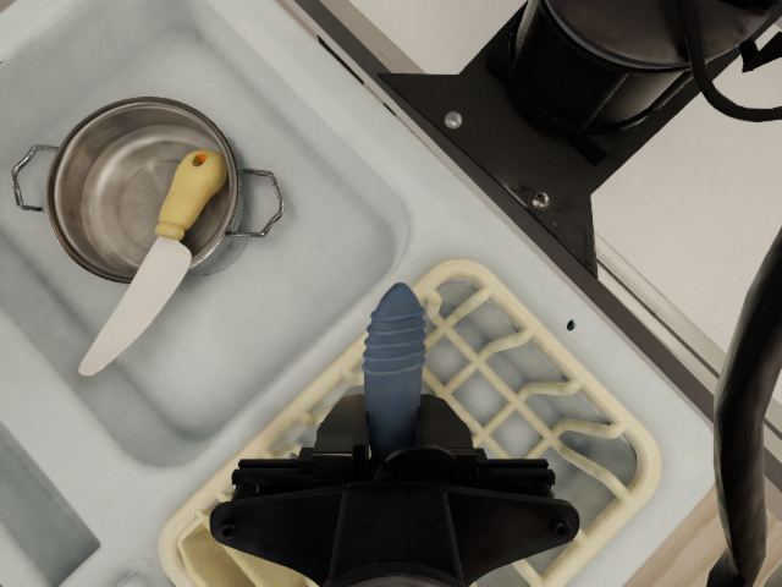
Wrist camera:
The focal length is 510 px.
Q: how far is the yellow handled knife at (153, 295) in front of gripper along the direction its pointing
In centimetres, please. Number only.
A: 5.1
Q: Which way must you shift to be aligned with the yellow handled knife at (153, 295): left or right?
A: left
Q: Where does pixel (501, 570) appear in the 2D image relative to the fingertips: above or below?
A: below
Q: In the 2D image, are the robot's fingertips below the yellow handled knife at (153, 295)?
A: yes
